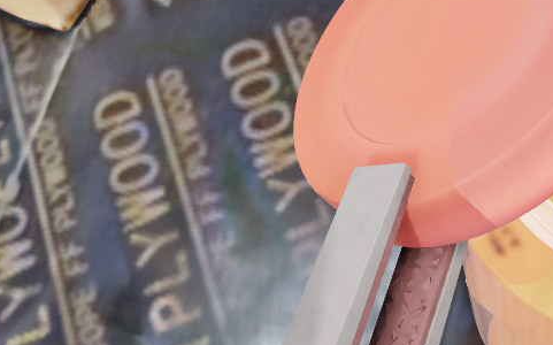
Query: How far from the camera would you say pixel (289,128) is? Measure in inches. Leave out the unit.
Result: 26.4
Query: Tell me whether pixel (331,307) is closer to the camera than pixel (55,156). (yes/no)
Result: yes
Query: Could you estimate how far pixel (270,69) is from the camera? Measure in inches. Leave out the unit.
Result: 27.3
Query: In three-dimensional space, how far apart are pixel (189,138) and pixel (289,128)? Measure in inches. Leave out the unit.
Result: 2.6
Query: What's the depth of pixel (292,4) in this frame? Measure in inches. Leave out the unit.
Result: 28.0
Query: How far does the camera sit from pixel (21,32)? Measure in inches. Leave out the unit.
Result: 29.7
